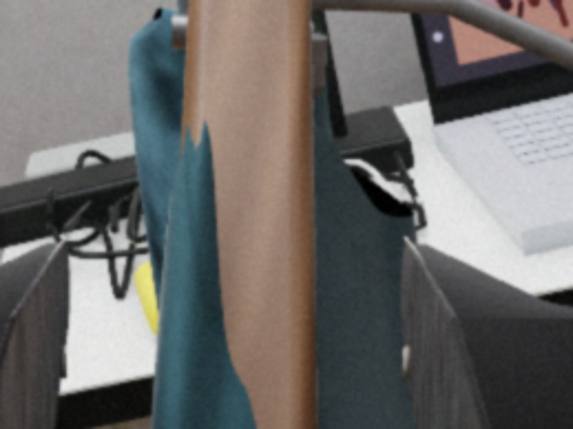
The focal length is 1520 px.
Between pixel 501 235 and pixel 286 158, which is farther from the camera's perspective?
pixel 501 235

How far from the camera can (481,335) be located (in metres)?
0.094

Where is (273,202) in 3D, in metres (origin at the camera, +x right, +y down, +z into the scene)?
(-0.001, -0.001, 0.133)

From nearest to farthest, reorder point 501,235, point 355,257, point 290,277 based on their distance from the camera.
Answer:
point 290,277, point 355,257, point 501,235

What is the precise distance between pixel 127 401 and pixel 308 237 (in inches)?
27.82

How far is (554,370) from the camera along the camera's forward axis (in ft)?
0.293

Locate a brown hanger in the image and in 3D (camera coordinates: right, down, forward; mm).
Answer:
[268, 315], at (-1, 8, 126)

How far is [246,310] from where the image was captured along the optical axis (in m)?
0.126

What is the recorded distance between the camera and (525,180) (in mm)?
942

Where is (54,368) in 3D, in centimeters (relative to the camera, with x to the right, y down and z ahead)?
(-1.8, 1.2, 11.8)

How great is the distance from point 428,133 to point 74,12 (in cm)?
35.2

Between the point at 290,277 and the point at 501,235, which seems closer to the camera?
the point at 290,277

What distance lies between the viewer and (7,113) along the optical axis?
4.321 feet

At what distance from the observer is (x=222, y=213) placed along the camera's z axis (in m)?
0.132

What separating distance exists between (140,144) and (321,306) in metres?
0.321

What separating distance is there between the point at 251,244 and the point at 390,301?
3.53 inches

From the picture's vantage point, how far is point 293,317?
0.126m

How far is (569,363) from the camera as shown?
9.0 cm
